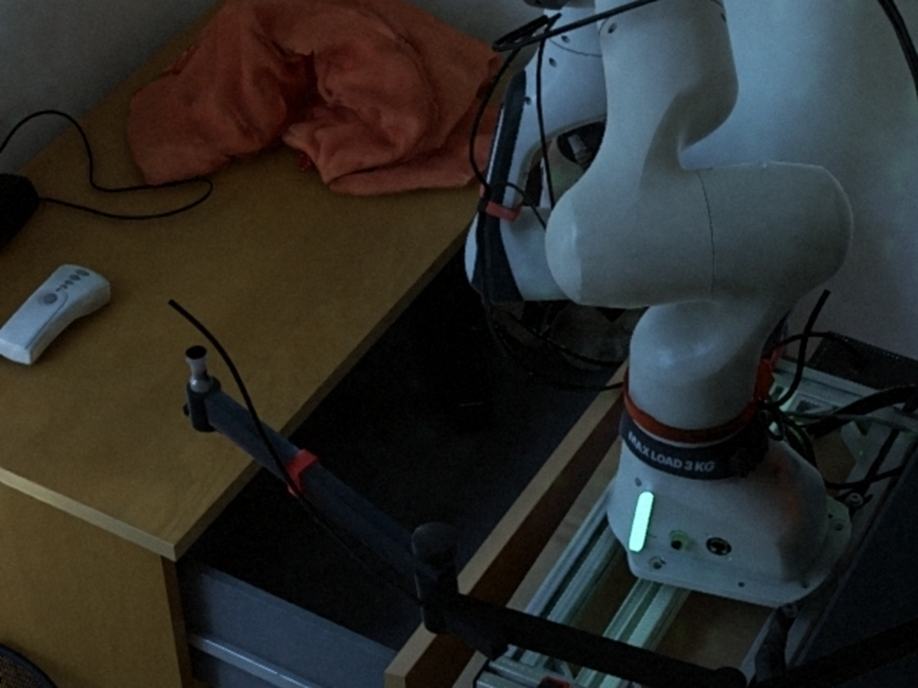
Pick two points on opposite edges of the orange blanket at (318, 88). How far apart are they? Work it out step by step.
Physical span ~ 36.5 cm
Opposite edges: (155, 81), (475, 95)
Apparent span = sqrt((475 - 155)**2 + (95 - 81)**2) = 320 px
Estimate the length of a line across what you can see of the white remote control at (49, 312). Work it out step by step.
Physical span ~ 4.8 cm
Opposite edges: (34, 293), (63, 329)
Apparent span = sqrt((63 - 34)**2 + (329 - 293)**2) = 46 px
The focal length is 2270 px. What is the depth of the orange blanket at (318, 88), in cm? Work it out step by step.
Depth = focal length * physical span / apparent span = 2270 * 36.5 / 320 = 258.9 cm
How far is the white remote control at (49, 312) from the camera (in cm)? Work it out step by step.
Depth = focal length * physical span / apparent span = 2270 * 4.8 / 46 = 236.9 cm
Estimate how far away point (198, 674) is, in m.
2.305
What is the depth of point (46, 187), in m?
2.479
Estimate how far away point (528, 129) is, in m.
2.217
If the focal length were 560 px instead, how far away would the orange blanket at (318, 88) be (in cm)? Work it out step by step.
Depth = focal length * physical span / apparent span = 560 * 36.5 / 320 = 63.9 cm
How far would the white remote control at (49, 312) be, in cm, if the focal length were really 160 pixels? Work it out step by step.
Depth = focal length * physical span / apparent span = 160 * 4.8 / 46 = 16.7 cm
